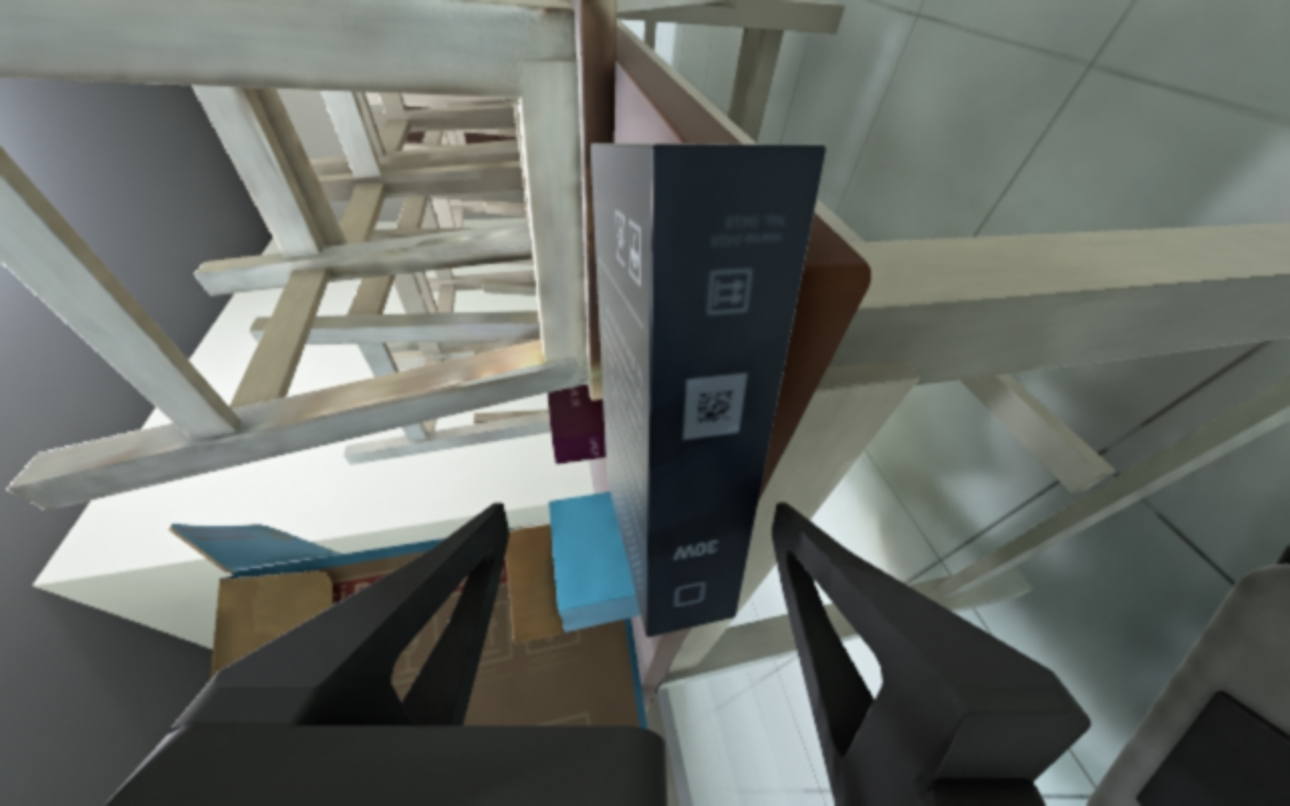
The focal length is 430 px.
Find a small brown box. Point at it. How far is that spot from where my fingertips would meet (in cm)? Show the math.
Where the fingertips would meet: pixel (640, 517), depth ≈ 14.1 cm
Small brown box: pixel (531, 589), depth ≈ 32.6 cm
Forward = object depth − fingertip depth = 32.6 − 14.1 = 18.5 cm
Right of the fingertips ≈ -8.5 cm
Down from the fingertips ≈ 10.5 cm
Straight-line distance = √(forward² + right² + down²) = √(18.5² + (-8.5)² + 10.5²) = 22.9 cm
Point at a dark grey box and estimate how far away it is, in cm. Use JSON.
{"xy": [726, 252], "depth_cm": 9.1}
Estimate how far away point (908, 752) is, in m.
0.074
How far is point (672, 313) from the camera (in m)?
0.095
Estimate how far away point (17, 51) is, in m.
0.202
